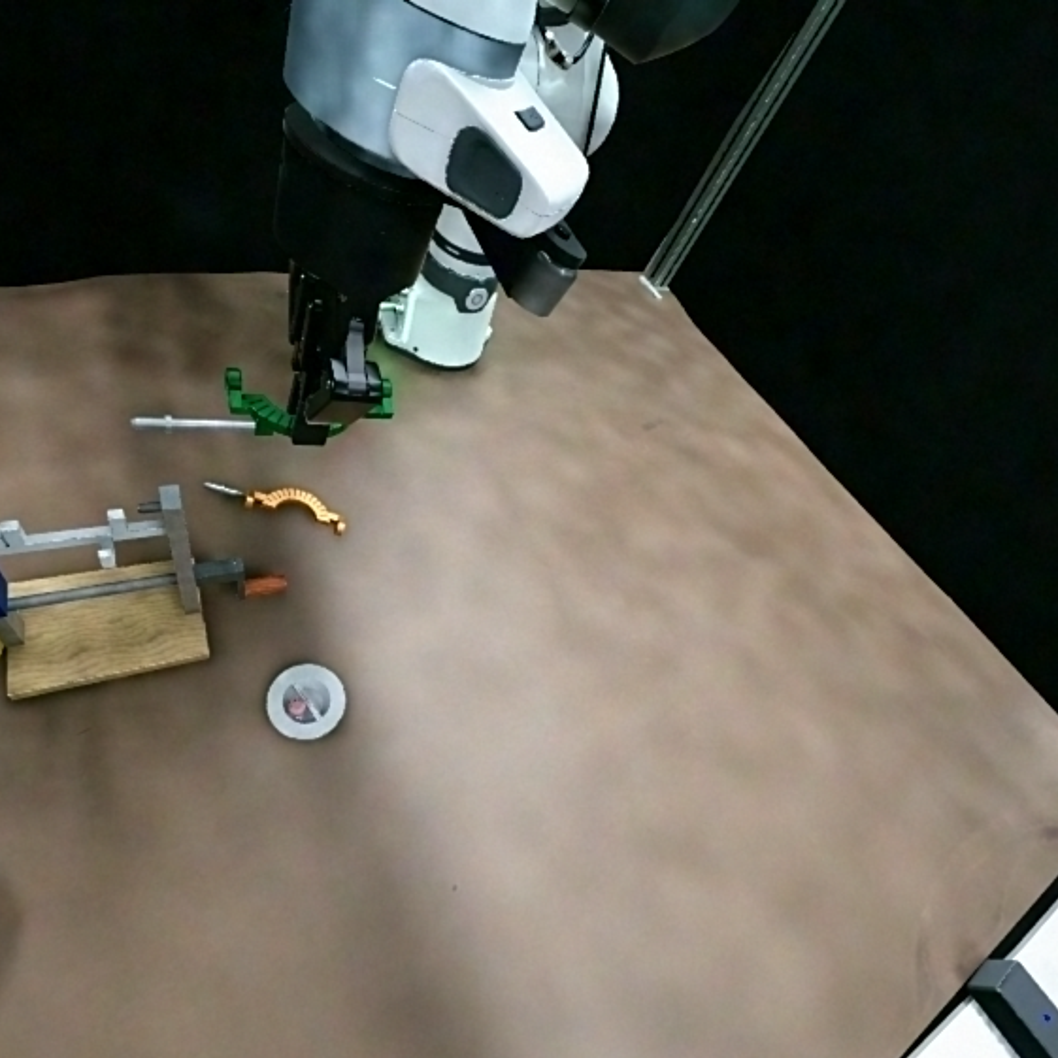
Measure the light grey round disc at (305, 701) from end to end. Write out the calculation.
Real size ≈ 7.3 cm
Endpoints: (278, 729), (333, 674)
Apparent size = √((333 − 278)² + (729 − 674)²) = 78 px
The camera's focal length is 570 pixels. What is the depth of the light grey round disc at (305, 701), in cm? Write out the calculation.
Depth = focal length × real size / apparent size = 570 × 7.3 / 78 = 53.3 cm
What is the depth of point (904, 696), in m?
0.794
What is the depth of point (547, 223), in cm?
22.9
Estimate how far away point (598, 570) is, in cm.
76.7
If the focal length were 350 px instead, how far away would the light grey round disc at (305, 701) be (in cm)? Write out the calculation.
Depth = focal length × real size / apparent size = 350 × 7.3 / 78 = 32.8 cm
